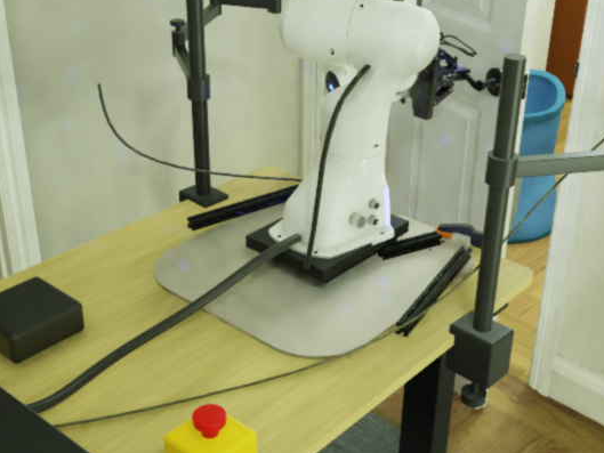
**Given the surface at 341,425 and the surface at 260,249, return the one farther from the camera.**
the surface at 260,249

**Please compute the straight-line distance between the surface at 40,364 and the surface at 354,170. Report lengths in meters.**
0.57 meters

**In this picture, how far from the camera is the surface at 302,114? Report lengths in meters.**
2.82 meters

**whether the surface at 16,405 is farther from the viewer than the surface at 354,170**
nope

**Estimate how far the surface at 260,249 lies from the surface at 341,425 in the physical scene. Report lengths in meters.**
0.41 meters

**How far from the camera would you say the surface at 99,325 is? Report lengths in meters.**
1.37 meters

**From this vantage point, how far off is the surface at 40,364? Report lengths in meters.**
1.29 meters

